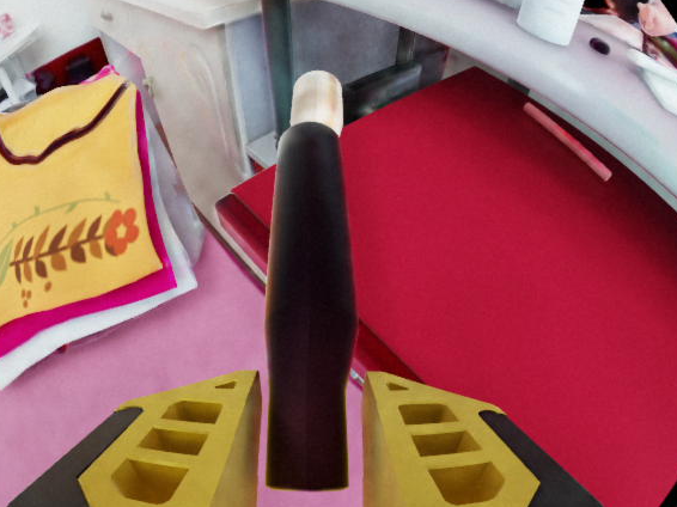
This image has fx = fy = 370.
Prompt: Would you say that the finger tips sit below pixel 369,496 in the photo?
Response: No.

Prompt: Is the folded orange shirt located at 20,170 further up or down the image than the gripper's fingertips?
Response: The folded orange shirt located at 20,170 is further up in the image.

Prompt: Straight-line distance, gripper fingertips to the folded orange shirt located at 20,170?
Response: The gap is 33.9 cm.

